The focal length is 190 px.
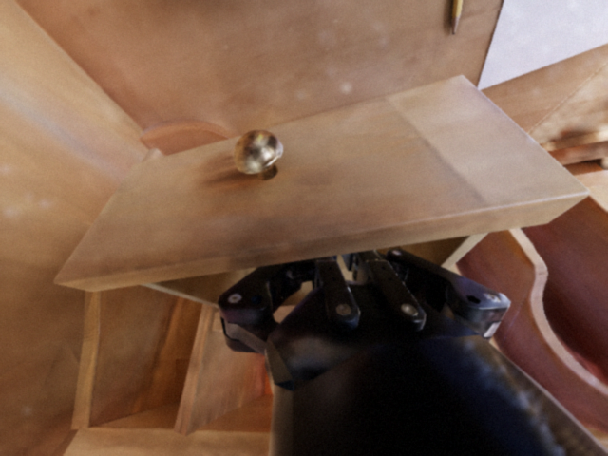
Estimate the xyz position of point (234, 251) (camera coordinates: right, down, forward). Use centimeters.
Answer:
(-2.7, 0.9, 7.4)

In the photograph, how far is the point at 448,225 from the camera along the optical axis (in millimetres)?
65

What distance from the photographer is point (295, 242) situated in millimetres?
70

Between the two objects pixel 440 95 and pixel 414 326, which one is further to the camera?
pixel 440 95

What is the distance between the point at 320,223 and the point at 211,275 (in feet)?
0.47

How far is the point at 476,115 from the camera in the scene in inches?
3.19

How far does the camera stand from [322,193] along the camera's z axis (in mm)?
78

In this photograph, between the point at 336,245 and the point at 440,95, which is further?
the point at 440,95

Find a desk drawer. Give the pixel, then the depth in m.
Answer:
(193, 203), 0.094 m

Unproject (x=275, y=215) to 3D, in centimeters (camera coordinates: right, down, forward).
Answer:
(-1.2, -0.5, 7.8)

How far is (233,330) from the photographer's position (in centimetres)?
8.4

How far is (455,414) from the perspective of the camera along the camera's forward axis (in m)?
0.03

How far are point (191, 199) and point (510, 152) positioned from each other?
0.433 feet

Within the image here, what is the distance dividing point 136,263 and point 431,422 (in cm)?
10.6

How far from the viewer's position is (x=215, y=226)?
0.271 feet

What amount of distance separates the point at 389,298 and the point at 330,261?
3.4 centimetres

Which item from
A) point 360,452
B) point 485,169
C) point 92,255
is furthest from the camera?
point 92,255

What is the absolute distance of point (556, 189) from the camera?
58 mm
